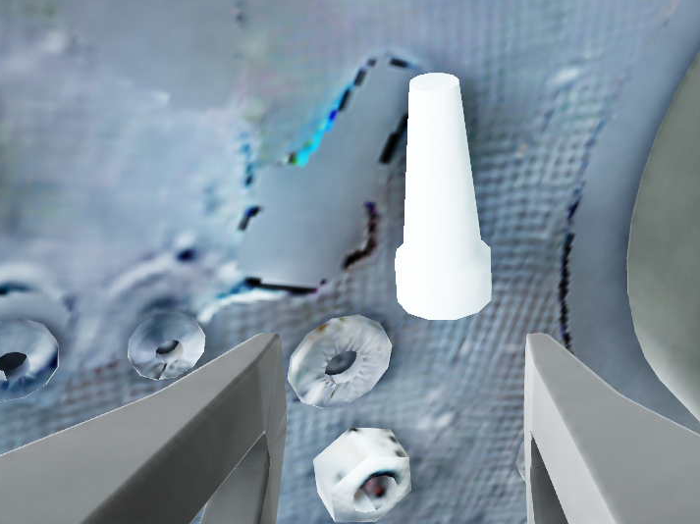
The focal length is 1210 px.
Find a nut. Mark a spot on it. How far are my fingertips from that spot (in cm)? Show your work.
Where the fingertips would meet: pixel (404, 376), depth ≈ 15.9 cm
Nut: pixel (369, 479), depth ≈ 21.7 cm
Ahead = object depth − fingertip depth = 21.7 − 15.9 = 5.8 cm
Right of the fingertips ≈ -0.9 cm
Down from the fingertips ≈ 2.5 cm
Distance = √(ahead² + right² + down²) = √(5.8² + (-0.9)² + 2.5²) = 6.4 cm
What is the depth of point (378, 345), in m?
0.209
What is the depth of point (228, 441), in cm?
12.6
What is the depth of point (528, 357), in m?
0.149
